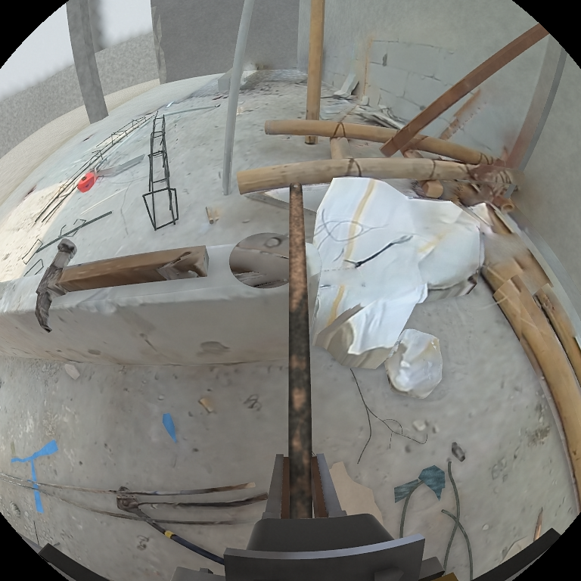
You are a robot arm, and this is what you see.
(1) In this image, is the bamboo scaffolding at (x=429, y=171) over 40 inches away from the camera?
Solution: no
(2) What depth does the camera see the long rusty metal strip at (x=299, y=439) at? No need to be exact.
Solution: 4 inches
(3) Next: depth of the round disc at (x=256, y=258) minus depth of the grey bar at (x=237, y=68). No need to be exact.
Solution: -7 inches
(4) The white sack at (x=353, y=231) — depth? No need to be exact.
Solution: 18 inches
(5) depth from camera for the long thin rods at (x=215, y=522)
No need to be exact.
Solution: 9 inches
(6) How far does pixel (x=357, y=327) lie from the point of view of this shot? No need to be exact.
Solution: 15 inches
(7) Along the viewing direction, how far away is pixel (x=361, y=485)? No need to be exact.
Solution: 11 inches
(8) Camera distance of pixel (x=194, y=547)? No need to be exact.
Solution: 8 inches
